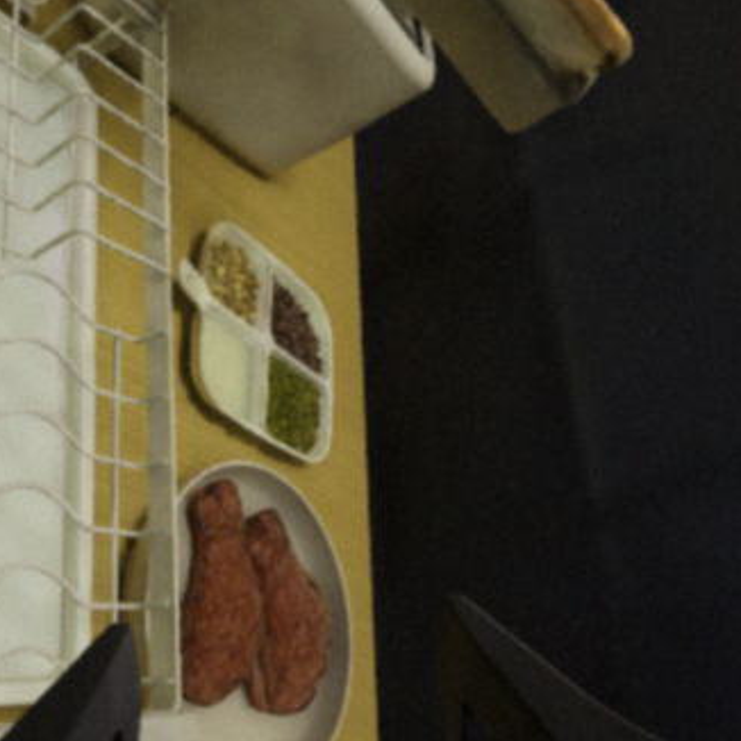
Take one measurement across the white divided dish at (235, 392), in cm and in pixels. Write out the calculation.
Actual span ≈ 17.2 cm
Opposite edges: (243, 232), (275, 445)
Span in pixels = √((275 - 243)² + (445 - 232)²) = 215 px
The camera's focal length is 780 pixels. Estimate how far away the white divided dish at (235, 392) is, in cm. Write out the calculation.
Distance = focal length · actual span / span in pixels = 780 · 17.2 / 215 = 62.4 cm
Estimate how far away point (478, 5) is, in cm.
41.5
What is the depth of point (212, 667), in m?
0.474
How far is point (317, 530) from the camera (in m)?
0.578
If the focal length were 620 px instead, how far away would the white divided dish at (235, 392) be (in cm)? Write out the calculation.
Distance = focal length · actual span / span in pixels = 620 · 17.2 / 215 = 49.6 cm
